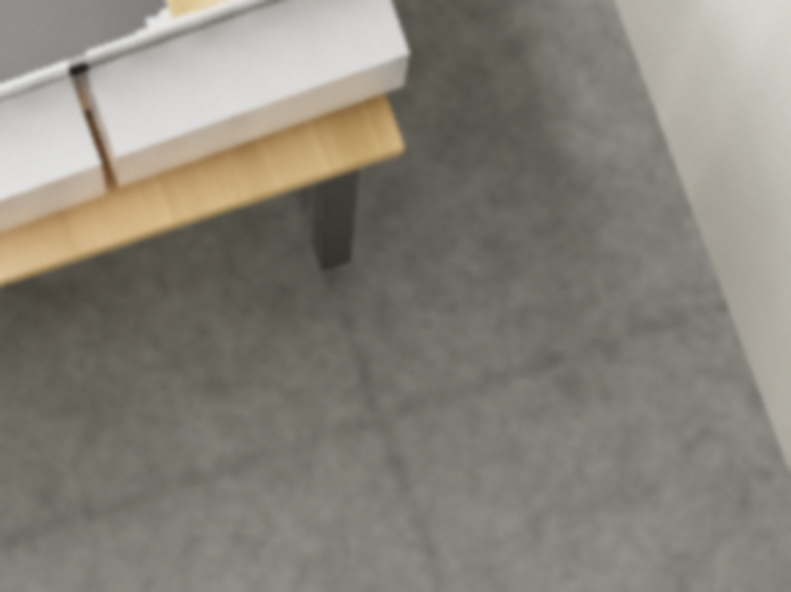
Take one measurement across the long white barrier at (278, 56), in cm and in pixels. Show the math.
Physical size ≈ 34.2 cm
Opposite edges: (93, 122), (396, 15)
Apparent size = √((396 − 93)² + (122 − 15)²) = 321 px
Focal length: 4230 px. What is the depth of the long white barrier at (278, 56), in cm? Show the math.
Distance from the camera = focal length × physical size ÷ apparent size = 4230 × 34.2 ÷ 321 = 450.7 cm
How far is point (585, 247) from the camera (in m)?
5.352
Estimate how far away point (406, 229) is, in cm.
536.6
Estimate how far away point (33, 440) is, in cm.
532.4
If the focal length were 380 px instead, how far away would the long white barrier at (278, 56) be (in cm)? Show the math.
Distance from the camera = focal length × physical size ÷ apparent size = 380 × 34.2 ÷ 321 = 40.5 cm
